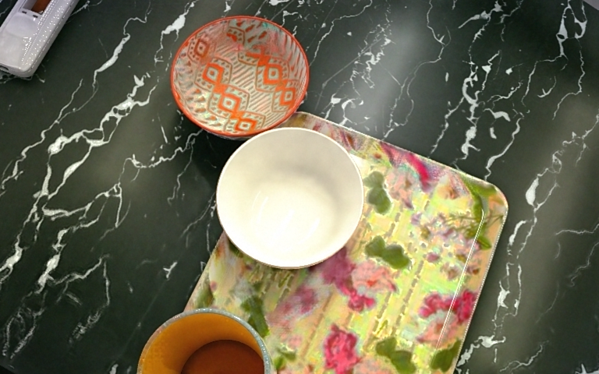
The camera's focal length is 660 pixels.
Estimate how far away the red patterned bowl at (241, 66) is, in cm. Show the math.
Real size ≈ 11.4 cm
Opposite edges: (185, 40), (293, 112)
Apparent size = √((293 - 185)² + (112 - 40)²) = 130 px
Distance = focal length · real size / apparent size = 660 · 11.4 / 130 = 57.9 cm
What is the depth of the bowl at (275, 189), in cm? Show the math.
Real size ≈ 11.6 cm
Opposite edges: (216, 197), (364, 197)
Apparent size = 364 - 216 = 148 px
Distance = focal length · real size / apparent size = 660 · 11.6 / 148 = 51.7 cm
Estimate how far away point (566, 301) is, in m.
0.552
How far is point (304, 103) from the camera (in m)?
0.618
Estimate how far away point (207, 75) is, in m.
0.606
